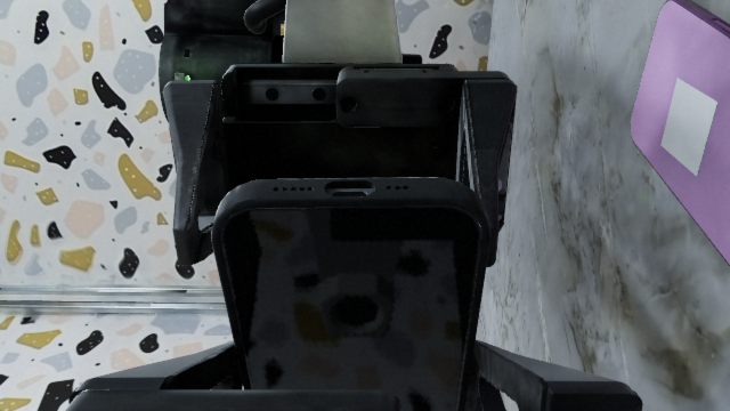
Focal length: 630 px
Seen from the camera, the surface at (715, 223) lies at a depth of 24.2 centimeters.
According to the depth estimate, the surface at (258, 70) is 27.2 centimeters from the camera.
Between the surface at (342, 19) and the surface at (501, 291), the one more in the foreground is the surface at (342, 19).
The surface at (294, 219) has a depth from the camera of 16.6 centimeters.
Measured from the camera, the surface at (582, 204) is 40.6 centimeters away.
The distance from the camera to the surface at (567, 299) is 43.1 centimeters.
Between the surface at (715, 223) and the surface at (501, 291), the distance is 39.7 centimeters.
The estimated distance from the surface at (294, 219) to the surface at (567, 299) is 31.4 centimeters.
